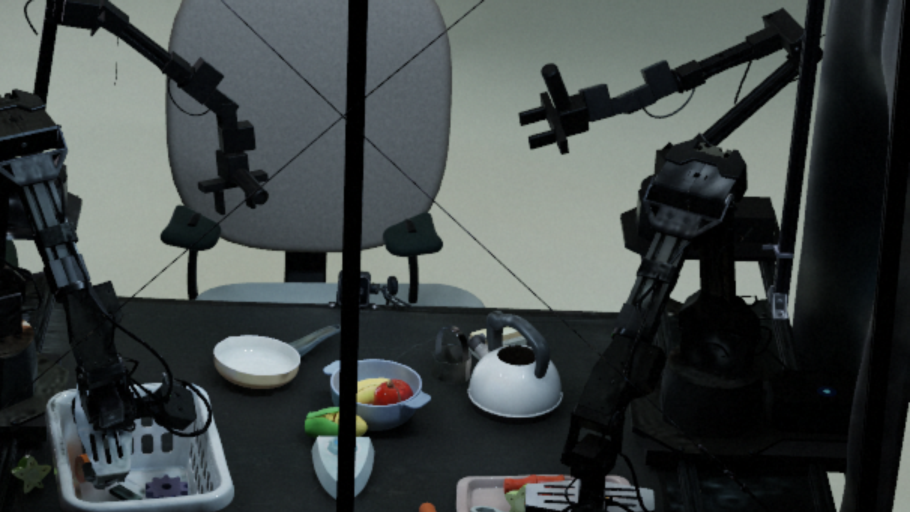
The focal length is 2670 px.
Q1. check: width of the domed kitchenware < 0.076 m? (yes/no)
A1. No

